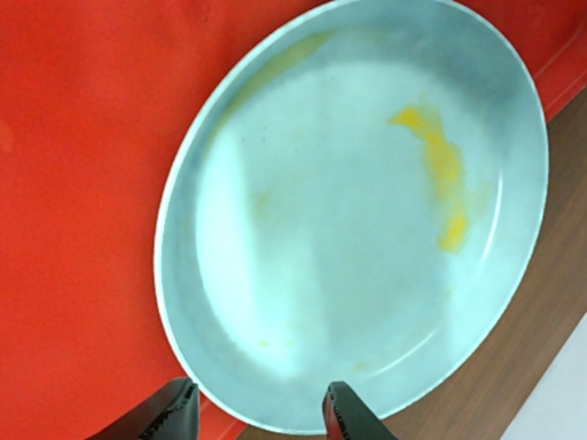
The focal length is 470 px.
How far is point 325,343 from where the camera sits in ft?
0.727

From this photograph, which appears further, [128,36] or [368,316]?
[368,316]

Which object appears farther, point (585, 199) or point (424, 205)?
point (585, 199)

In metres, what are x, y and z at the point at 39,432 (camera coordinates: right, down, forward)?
(-0.099, 0.083, 0.182)

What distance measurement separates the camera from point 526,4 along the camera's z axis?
224 millimetres

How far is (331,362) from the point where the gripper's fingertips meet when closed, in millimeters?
118

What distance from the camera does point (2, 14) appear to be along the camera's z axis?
0.125 metres

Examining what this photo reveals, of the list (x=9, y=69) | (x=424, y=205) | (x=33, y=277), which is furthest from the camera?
(x=424, y=205)

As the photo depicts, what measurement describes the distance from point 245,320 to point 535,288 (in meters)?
0.261

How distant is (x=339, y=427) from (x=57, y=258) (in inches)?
4.64

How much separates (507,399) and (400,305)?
25.6cm

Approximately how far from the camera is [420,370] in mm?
238

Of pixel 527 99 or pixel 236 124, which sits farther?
pixel 527 99

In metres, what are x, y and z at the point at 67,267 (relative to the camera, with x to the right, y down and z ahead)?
(-0.078, 0.016, 0.161)

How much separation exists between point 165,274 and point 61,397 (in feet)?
0.234

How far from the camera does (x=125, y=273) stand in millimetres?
173

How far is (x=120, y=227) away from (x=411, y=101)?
0.420ft

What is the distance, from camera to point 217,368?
18.8 cm

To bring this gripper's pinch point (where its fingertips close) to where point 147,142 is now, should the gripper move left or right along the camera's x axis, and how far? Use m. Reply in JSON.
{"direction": "left", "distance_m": 0.042}

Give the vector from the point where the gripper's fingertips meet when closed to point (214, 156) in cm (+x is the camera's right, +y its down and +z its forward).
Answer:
(-2.1, -6.8, 5.4)

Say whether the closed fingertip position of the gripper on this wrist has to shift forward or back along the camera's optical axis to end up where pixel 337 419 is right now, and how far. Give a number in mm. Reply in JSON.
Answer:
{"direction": "back", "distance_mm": 28}

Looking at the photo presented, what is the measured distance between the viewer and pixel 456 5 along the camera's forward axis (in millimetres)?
168

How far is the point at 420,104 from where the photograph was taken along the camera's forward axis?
0.665 ft

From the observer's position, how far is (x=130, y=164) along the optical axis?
158mm

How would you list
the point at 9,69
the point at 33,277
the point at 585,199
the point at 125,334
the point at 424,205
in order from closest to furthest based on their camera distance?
the point at 9,69
the point at 33,277
the point at 125,334
the point at 424,205
the point at 585,199

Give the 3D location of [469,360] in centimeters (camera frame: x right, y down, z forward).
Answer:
(13.2, 10.5, 35.0)

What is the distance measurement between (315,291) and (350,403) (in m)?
0.115
